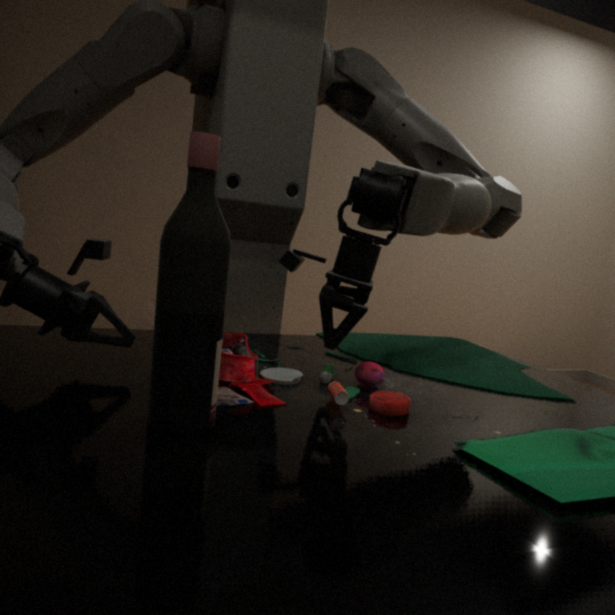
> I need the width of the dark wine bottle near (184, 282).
Close to 6.7 cm.
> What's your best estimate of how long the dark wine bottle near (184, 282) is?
Looks like 25.9 cm.
